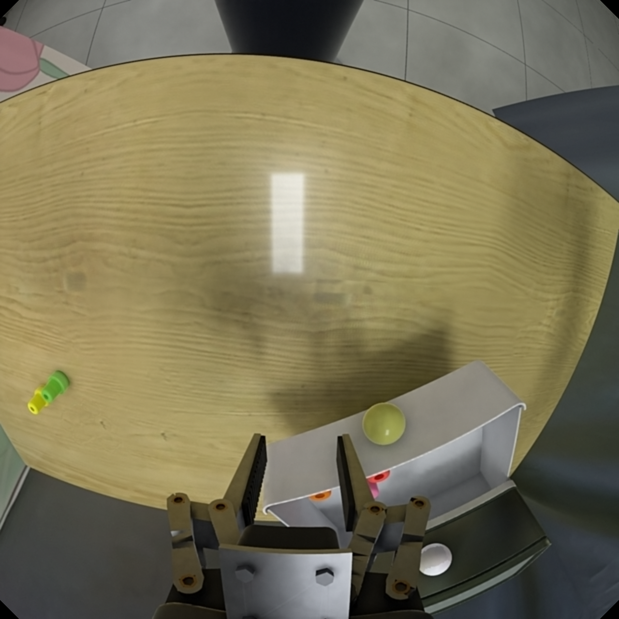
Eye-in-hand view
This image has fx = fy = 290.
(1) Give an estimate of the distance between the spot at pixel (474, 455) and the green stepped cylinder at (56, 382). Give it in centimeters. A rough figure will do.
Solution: 48 cm
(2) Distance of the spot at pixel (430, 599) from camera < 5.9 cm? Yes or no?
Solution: no
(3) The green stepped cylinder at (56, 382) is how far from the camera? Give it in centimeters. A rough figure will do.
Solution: 24 cm
